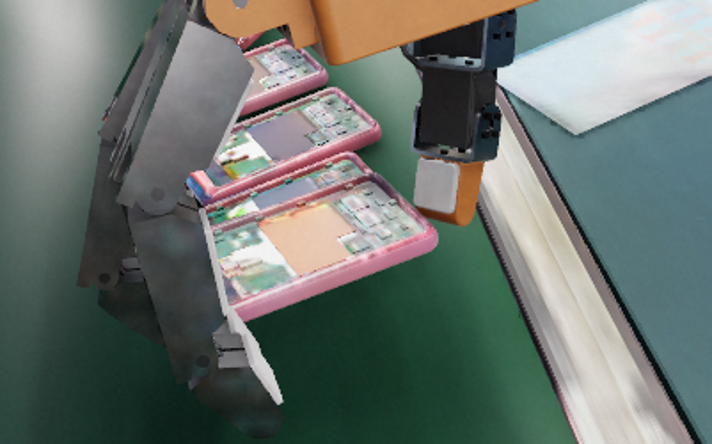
1. Compute the depth of pixel x=451, y=251 in camera coordinates.
21.8 in
2. Give the 3D distance separating the sticker sheet at x=601, y=79 and pixel x=650, y=402.
10.3 in
3. Compare the depth of pixel x=249, y=395 and the sticker sheet at x=601, y=79; which is closer to the camera?
pixel x=249, y=395
4. Could you estimate how far pixel x=650, y=402 is from the camera?
17.9 in
5. Depth estimate for pixel x=299, y=281, please.
17.8 in
6. What is the depth value of pixel x=137, y=75?
15.2 in
